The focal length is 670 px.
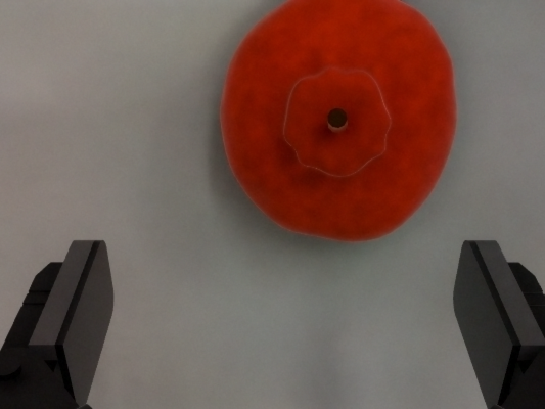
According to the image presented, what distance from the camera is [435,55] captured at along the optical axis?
0.209m

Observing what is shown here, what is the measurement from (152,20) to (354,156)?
0.109m

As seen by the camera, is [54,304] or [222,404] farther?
[222,404]

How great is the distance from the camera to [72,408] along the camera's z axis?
113mm

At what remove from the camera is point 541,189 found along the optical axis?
0.873ft

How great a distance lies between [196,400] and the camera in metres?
0.288

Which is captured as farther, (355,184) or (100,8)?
(100,8)

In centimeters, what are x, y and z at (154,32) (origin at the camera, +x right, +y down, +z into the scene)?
(-4.5, -6.6, 25.6)

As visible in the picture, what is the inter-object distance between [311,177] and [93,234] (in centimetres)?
10.9

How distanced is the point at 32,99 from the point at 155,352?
115 mm

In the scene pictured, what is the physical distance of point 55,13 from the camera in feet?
0.839

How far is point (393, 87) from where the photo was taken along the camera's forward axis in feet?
0.659

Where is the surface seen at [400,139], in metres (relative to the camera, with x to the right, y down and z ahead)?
(0.039, -0.020, 0.204)

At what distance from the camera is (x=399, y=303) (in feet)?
0.909

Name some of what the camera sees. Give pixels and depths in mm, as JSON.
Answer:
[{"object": "red-orange fruit", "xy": [314, 148], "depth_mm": 192}]

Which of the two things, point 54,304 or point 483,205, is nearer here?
point 54,304

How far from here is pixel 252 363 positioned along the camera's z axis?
0.284 m

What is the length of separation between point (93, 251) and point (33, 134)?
0.131m
